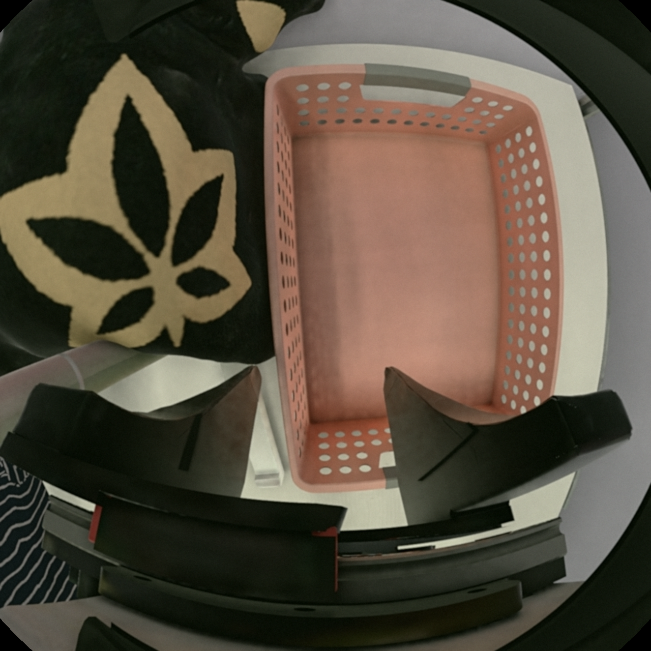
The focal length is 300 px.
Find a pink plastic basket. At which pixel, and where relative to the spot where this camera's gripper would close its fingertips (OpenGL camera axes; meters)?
(428, 305), offset (0.094, 0.036, -0.115)

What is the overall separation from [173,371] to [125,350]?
172 mm

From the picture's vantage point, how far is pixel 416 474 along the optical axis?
3.83 inches

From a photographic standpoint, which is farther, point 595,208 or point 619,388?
point 619,388

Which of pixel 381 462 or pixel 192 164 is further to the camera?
pixel 381 462

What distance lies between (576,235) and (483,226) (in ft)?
0.451

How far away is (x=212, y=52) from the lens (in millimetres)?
125

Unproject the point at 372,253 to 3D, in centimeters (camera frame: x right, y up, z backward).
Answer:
(4.0, 6.2, -25.2)

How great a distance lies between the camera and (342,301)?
260mm

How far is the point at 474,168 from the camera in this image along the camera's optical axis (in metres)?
0.238

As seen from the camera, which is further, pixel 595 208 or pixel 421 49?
pixel 595 208

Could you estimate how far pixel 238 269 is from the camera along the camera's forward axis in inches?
5.69

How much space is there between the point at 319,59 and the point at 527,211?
0.246 meters

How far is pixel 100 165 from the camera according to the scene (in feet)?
0.264

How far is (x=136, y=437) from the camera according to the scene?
0.049 meters

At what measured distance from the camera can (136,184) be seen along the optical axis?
0.304 feet

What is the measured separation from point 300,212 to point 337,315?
9.5 centimetres

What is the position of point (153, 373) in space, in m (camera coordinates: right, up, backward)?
(-0.178, -0.050, -0.275)
